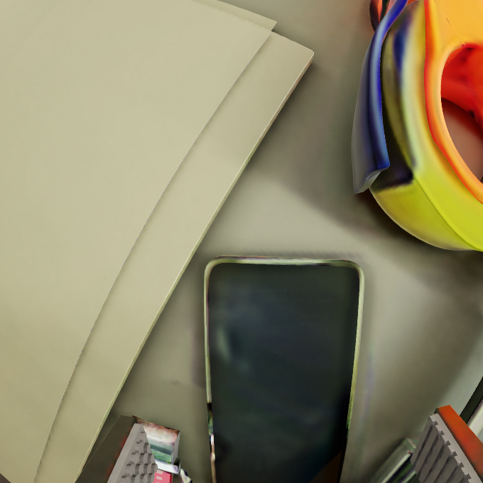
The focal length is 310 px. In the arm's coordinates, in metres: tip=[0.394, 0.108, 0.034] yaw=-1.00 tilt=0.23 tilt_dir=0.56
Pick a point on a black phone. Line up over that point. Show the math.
Black phone: at (267, 371)
Spot straight below the gripper: (278, 358)
Offset right in the picture ≈ -0.005 m
Offset up in the picture ≈ -0.008 m
Picture right, in the arm's axes = (cos(yaw), sin(yaw)) = (cos(-1.00), sin(-1.00)) = (0.540, -0.841)
Picture up, in the arm's axes = (-sin(yaw), cos(yaw)) = (0.841, 0.540)
Move = offset right · picture right + offset up · picture up = -0.005 · (0.540, -0.841) + (-0.008) · (0.841, 0.540) = (-0.009, 0.000) m
New position = tip + move = (0.394, 0.108) + (-0.009, 0.000) = (0.385, 0.108) m
Distance to move = √((-0.009)² + 0.000²) = 0.009 m
Lined up before the move (within 0.02 m)? 0.009 < 0.02, so yes
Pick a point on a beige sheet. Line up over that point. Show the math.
Beige sheet: at (150, 260)
Spot straight below the gripper: (278, 358)
Offset right in the picture ≈ -0.062 m
Offset up in the picture ≈ 0.047 m
Picture right, in the arm's axes = (cos(yaw), sin(yaw)) = (cos(-1.00), sin(-1.00)) = (0.540, -0.841)
Picture up, in the arm's axes = (-sin(yaw), cos(yaw)) = (0.841, 0.540)
Move = offset right · picture right + offset up · picture up = -0.062 · (0.540, -0.841) + 0.047 · (0.841, 0.540) = (0.006, 0.078) m
New position = tip + move = (0.394, 0.108) + (0.006, 0.078) = (0.400, 0.186) m
Distance to move = √(0.006² + 0.078²) = 0.078 m
Lined up before the move (within 0.02 m)? 0.078 ≥ 0.02, so no
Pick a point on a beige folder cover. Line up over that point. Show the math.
Beige folder cover: at (6, 173)
Spot straight below the gripper: (278, 358)
Offset right in the picture ≈ -0.166 m
Offset up in the picture ≈ 0.095 m
Picture right, in the arm's axes = (cos(yaw), sin(yaw)) = (cos(-1.00), sin(-1.00)) = (0.540, -0.841)
Picture up, in the arm's axes = (-sin(yaw), cos(yaw)) = (0.841, 0.540)
Move = offset right · picture right + offset up · picture up = -0.166 · (0.540, -0.841) + 0.095 · (0.841, 0.540) = (-0.010, 0.191) m
New position = tip + move = (0.394, 0.108) + (-0.010, 0.191) = (0.384, 0.299) m
Distance to move = √((-0.010)² + 0.191²) = 0.191 m
Lined up before the move (within 0.02 m)? 0.191 ≥ 0.02, so no
